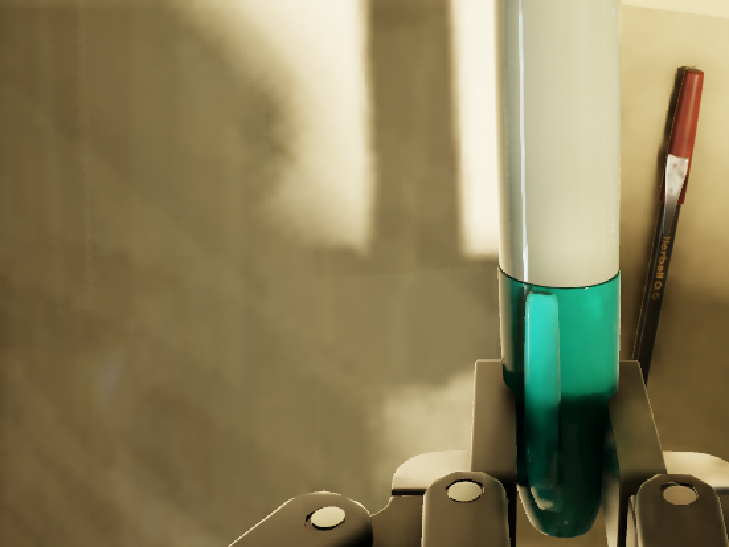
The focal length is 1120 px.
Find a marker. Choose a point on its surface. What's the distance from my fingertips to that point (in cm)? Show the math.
Where the fingertips would meet: at (557, 408), depth ≈ 20.4 cm
Marker: at (572, 305), depth ≈ 17.6 cm
Forward = object depth - fingertip depth = 17.6 - 20.4 = -2.8 cm
Right of the fingertips ≈ 0.1 cm
Down from the fingertips ≈ -1.9 cm
Straight-line distance = √(forward² + right² + down²) = √((-2.8)² + 0.1² + (-1.9)²) = 3.4 cm
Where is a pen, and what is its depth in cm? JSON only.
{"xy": [683, 122], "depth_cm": 44.8}
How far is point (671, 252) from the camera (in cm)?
47.6
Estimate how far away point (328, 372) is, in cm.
25.0
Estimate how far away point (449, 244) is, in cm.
23.8
